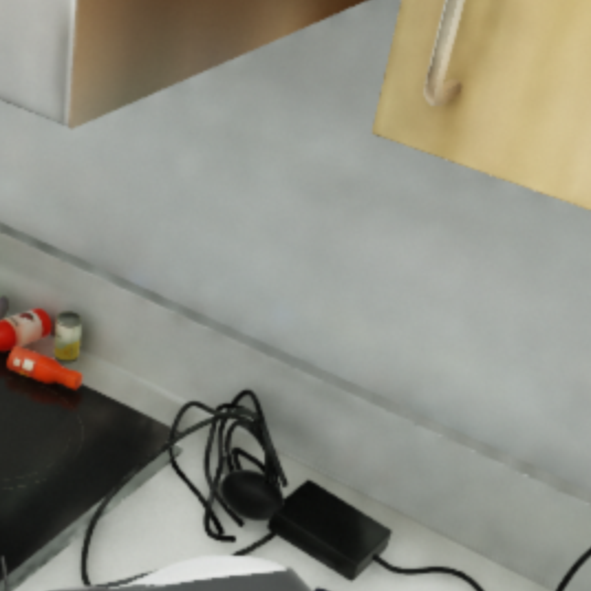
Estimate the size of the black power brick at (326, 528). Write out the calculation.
Actual size ≈ 9.4 cm
Opposite edges: (284, 502), (372, 556)
Apparent size = √((372 − 284)² + (556 − 502)²) = 103 px
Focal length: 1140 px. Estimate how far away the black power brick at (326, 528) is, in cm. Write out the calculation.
Distance from the camera = focal length × actual size / apparent size = 1140 × 9.4 / 103 = 104.0 cm
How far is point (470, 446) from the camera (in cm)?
103.0
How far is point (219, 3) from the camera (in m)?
0.420
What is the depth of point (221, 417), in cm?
108.0
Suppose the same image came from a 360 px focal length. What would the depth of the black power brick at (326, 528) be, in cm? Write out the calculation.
Distance from the camera = focal length × actual size / apparent size = 360 × 9.4 / 103 = 32.9 cm
